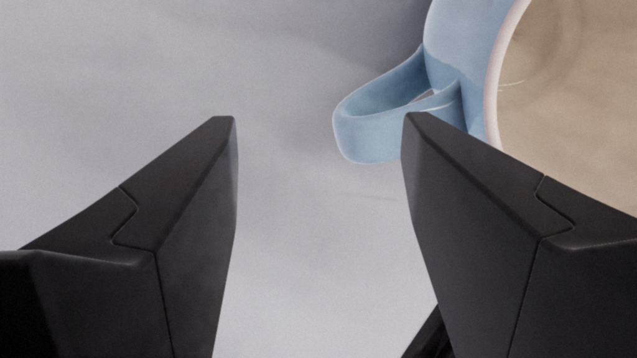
which farther pixel [446, 110] or pixel [480, 353]: Pixel [446, 110]
which farther pixel [414, 174] or pixel [469, 105]: Pixel [469, 105]
which farther pixel [474, 334] or pixel [54, 352]: Pixel [474, 334]
